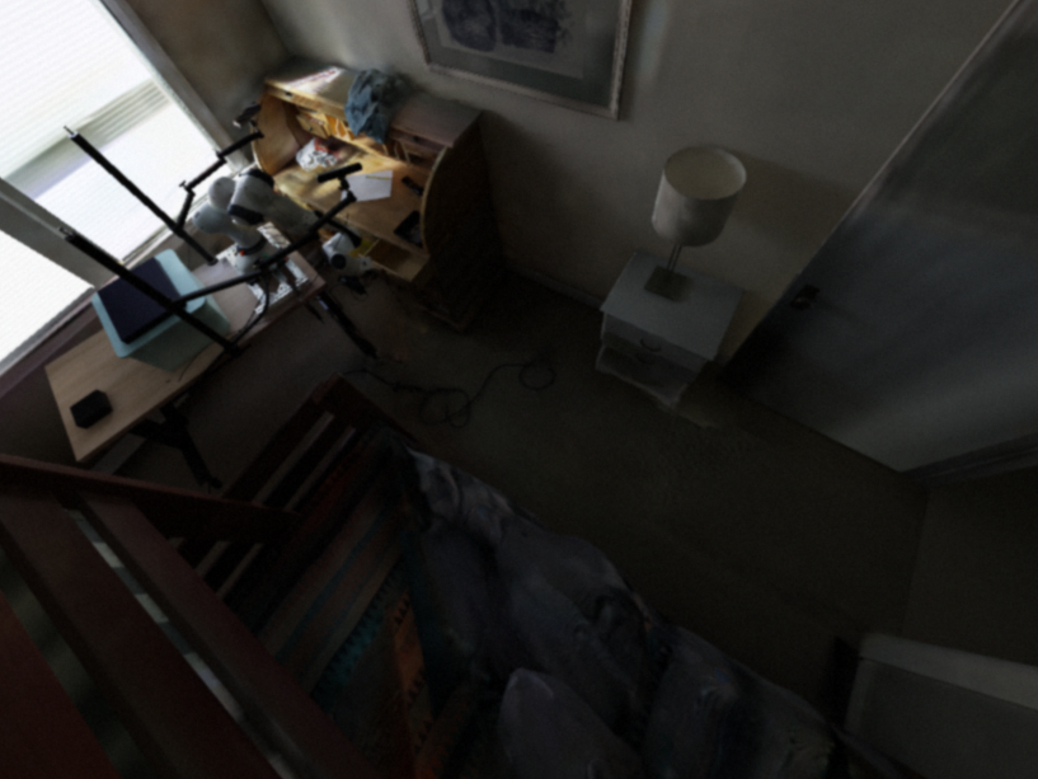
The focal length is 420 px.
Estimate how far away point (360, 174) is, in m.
2.406
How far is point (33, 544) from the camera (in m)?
0.736
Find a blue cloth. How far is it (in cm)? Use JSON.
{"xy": [369, 90], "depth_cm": 192.7}
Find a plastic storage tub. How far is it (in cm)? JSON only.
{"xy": [173, 343], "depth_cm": 181.0}
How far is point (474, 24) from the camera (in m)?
1.586
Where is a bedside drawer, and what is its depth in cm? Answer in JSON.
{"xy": [629, 350], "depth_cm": 204.7}
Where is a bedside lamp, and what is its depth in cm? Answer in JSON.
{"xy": [707, 192], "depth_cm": 157.7}
